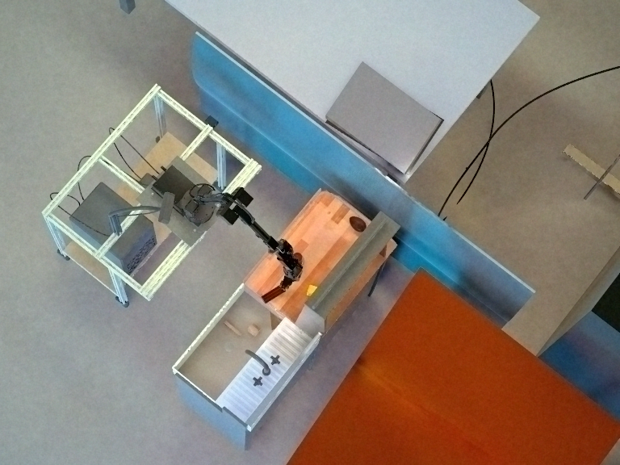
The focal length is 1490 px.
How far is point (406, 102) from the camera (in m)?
4.557
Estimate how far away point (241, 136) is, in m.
5.203
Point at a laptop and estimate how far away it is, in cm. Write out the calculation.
Location: (379, 129)
Endpoints: (342, 90), (426, 146)
Size in the image = √((426 − 342)² + (146 − 90)²) = 101 px
Actual size ≈ 30.9 cm
Depth = focal length × actual size / size in the image = 1490 × 30.9 / 101 = 455.9 cm
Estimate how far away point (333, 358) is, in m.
5.072
